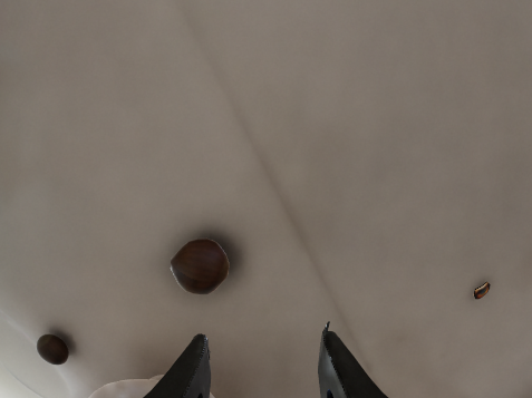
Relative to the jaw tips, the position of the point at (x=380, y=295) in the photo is higher.
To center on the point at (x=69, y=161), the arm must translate left.
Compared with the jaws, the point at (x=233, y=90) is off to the left.
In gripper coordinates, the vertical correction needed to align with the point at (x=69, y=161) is 43 mm up.
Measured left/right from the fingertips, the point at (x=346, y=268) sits 39 mm right.
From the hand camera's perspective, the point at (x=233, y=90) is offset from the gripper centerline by 74 mm up.
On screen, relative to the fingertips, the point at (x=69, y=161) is higher.
